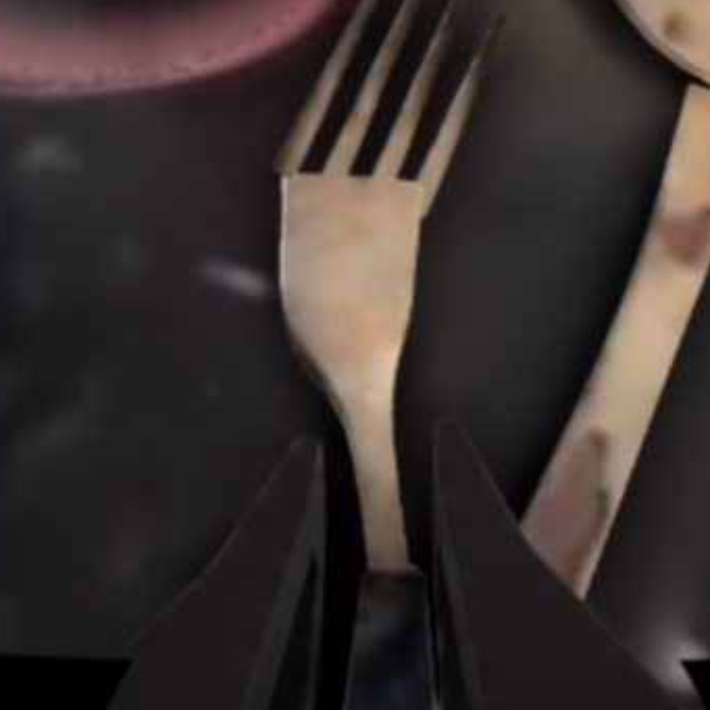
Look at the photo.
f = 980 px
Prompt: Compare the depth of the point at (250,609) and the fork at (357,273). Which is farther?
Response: The fork at (357,273) lies farther out.

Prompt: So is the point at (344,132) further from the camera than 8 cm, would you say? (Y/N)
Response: Y.

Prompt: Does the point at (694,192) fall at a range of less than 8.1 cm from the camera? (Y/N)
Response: N.

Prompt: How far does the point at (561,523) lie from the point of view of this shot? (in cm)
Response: Its depth is about 13.8 cm.

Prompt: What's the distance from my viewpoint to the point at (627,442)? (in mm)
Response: 139 mm, roughly.

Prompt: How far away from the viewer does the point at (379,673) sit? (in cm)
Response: About 13.0 cm from the camera.

